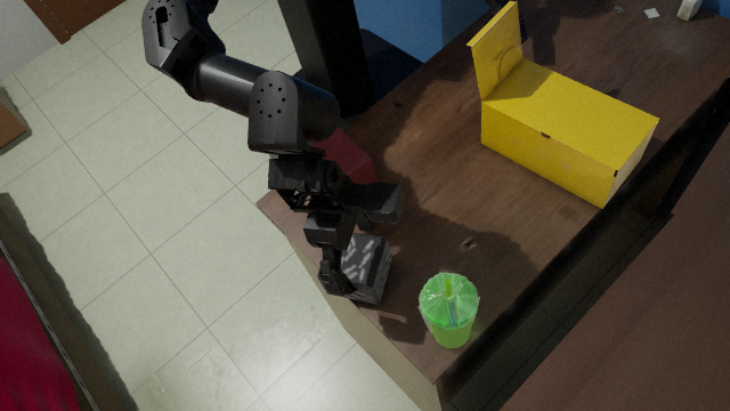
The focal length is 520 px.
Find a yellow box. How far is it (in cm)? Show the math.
Position in the image: (530, 121)
Edge pixels: (466, 45), (627, 177)
Span in pixels = √((627 - 466)² + (177 - 45)²) = 208 px
Real span ≈ 35.9 cm
Distance from the camera = focal length × real span / span in pixels = 520 × 35.9 / 208 = 89.8 cm
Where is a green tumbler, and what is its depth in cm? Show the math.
Position in the image: (443, 307)
Edge pixels: (418, 300), (474, 317)
Span in pixels = √((474 - 418)² + (317 - 300)²) = 59 px
Real span ≈ 8.2 cm
Distance from the camera = focal length × real span / span in pixels = 520 × 8.2 / 59 = 72.3 cm
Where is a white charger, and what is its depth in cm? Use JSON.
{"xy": [689, 6], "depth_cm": 112.3}
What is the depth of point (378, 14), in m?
2.256
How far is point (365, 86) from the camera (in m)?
1.744
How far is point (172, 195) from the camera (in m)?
2.136
